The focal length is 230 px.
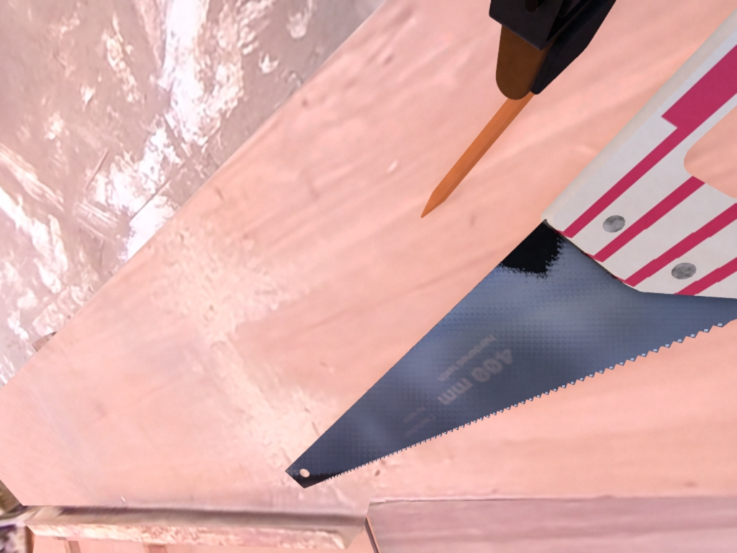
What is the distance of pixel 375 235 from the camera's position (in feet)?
0.612

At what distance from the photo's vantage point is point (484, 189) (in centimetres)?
15.5

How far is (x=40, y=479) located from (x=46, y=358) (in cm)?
73.9

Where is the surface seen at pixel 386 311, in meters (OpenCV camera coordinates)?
(0.015, 0.030, 0.204)

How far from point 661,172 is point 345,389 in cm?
27.0

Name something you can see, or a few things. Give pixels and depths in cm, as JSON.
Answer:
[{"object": "hand saw", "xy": [581, 304], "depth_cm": 14.9}, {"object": "orange pencil", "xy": [501, 117], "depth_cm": 13.6}]

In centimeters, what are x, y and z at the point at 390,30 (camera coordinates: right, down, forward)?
(1.4, -15.3, 14.5)

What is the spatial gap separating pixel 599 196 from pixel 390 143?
0.125 meters

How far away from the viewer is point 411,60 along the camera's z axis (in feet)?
0.481

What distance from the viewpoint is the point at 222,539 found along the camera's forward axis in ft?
1.195

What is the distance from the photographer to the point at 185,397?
345 millimetres

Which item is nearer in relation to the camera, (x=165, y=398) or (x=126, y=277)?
(x=126, y=277)

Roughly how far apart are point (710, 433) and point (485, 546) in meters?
0.253

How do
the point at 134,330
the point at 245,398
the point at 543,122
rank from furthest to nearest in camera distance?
the point at 134,330 → the point at 245,398 → the point at 543,122

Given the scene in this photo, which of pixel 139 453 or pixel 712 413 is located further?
pixel 139 453

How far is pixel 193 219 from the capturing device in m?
0.239

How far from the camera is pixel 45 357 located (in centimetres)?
45.7

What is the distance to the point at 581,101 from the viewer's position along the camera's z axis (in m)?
0.129
